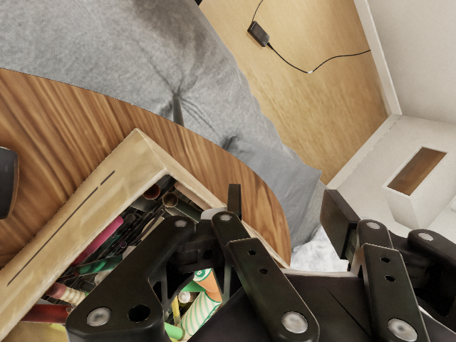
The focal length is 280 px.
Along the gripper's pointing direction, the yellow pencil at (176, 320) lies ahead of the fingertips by 9.3 centimeters.
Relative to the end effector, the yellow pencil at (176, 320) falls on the left.
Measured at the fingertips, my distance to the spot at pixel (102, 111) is 18.3 centimeters.
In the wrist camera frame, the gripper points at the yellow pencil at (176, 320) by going down.
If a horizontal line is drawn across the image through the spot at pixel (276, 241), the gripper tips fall above it.
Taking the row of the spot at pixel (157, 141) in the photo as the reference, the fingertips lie below it.
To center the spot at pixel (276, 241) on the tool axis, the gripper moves 3.6 centimeters right and 17.9 centimeters down.
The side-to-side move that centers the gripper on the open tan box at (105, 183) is 13.2 centimeters left.
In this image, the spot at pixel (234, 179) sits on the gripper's left.
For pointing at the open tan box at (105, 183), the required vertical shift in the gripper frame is down.
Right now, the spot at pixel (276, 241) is 28.2 centimeters from the gripper tips.
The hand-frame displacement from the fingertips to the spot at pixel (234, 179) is 2.8 centimeters left, 5.8 centimeters down and 17.1 centimeters forward.
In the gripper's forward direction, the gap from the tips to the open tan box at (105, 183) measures 5.2 centimeters.
